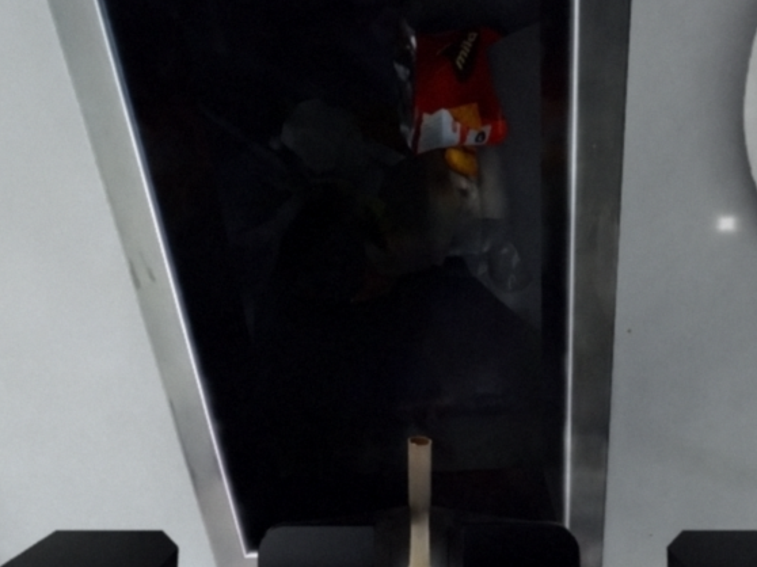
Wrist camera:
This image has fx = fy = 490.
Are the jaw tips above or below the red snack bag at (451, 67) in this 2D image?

below

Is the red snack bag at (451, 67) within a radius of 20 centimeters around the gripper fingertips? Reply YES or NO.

NO

